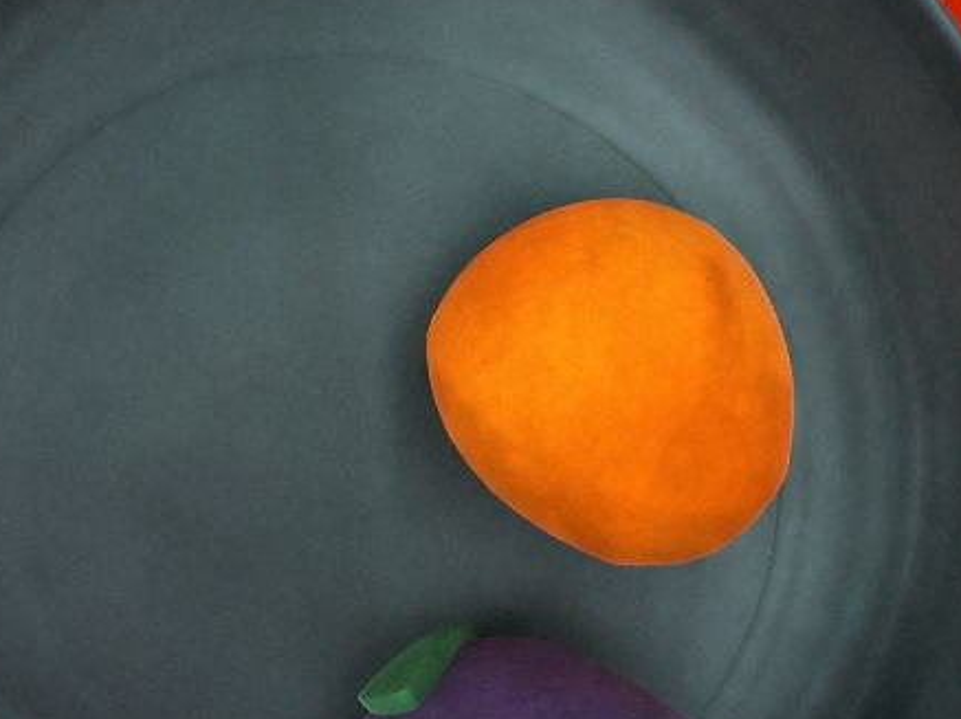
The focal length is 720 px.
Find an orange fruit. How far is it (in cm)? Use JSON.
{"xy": [539, 377], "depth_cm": 9.5}
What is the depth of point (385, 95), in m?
0.131
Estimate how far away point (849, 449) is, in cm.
14.2
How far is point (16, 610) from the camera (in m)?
0.148
